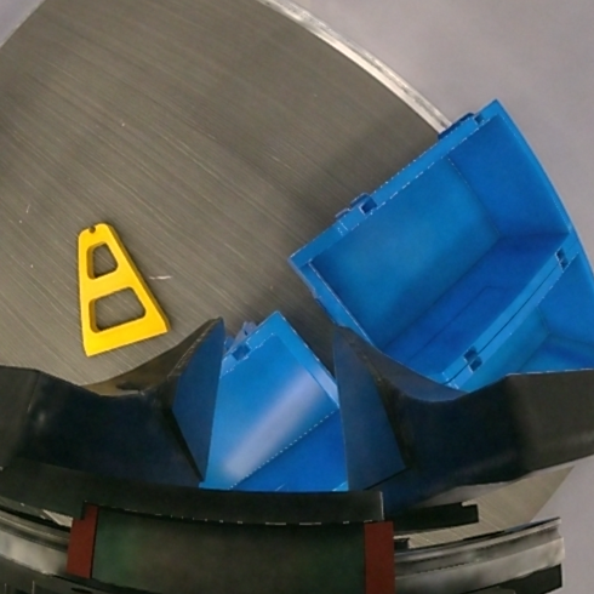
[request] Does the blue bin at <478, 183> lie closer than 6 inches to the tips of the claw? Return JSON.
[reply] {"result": false}
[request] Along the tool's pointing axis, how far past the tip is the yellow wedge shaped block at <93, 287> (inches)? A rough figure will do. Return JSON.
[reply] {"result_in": 5}
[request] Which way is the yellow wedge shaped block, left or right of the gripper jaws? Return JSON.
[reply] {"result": "left"}
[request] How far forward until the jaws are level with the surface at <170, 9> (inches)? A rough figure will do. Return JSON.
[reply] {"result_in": 15}
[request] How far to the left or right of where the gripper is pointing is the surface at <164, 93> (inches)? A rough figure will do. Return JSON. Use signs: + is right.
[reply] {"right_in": -5}
